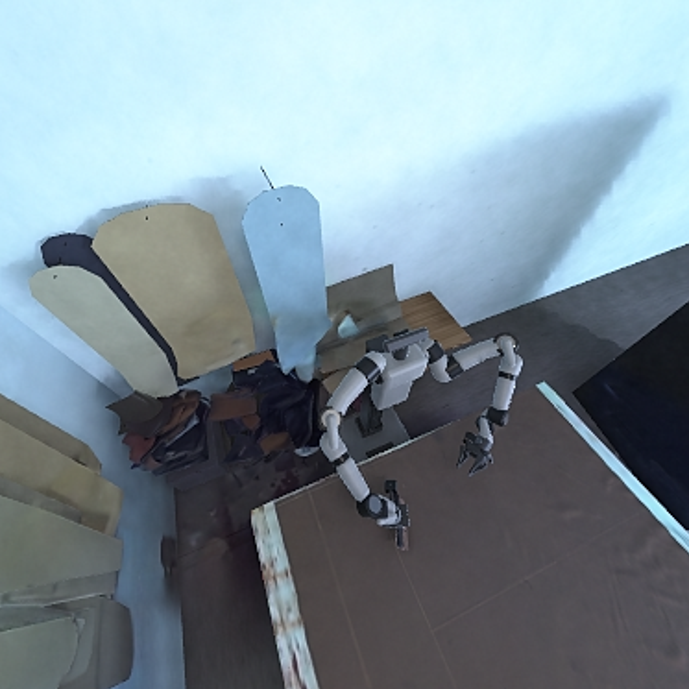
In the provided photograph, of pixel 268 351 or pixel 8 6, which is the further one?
pixel 268 351

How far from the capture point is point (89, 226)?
40.42 inches

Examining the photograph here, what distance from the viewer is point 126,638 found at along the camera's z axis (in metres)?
1.292

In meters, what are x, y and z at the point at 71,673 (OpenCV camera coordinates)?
(-0.885, 1.028, 1.002)

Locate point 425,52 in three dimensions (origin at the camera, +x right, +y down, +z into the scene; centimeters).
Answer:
(28.4, -109.0, 106.6)

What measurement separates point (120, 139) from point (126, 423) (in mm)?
1406

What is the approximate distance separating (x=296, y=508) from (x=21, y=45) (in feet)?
5.680

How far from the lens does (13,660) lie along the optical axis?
0.813 meters

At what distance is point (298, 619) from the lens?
3.868ft

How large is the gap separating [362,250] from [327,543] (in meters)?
1.402

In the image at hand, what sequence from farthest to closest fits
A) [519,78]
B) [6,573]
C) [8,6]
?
1. [519,78]
2. [6,573]
3. [8,6]

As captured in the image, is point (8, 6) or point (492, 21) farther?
point (492, 21)

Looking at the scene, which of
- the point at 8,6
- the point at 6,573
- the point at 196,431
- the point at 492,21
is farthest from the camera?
the point at 196,431

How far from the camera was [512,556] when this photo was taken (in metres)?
1.308

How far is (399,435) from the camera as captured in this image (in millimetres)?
2268

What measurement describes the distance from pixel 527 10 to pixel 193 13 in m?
1.211

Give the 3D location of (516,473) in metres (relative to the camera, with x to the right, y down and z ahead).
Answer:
(0.713, 0.534, 1.468)

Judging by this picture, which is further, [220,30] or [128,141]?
[128,141]

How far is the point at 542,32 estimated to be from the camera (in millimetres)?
1193

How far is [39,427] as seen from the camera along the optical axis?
113.6 cm

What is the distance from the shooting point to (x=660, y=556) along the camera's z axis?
4.361 feet

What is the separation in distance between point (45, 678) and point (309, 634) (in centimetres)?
76.9

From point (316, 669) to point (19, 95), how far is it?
1.964 meters
